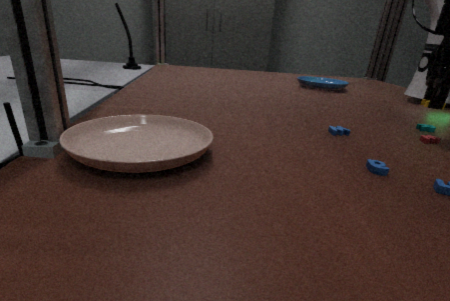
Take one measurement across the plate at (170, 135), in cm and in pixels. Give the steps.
Real span ≈ 18.9 cm
Edge pixels: (61, 144), (210, 144)
Span in pixels = 210 − 61 = 149 px
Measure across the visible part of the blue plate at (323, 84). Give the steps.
Real span ≈ 18.1 cm
Edge pixels: (297, 80), (345, 86)
Span in pixels = √((345 − 297)² + (86 − 80)²) = 48 px
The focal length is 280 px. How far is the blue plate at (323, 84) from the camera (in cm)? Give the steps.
Depth = focal length × real span / span in pixels = 280 × 18.1 / 48 = 105.6 cm
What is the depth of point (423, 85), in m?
0.928
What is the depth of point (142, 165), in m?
0.312
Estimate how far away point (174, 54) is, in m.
2.200
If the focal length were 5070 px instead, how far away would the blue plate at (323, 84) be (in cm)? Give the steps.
Depth = focal length × real span / span in pixels = 5070 × 18.1 / 48 = 1911.8 cm
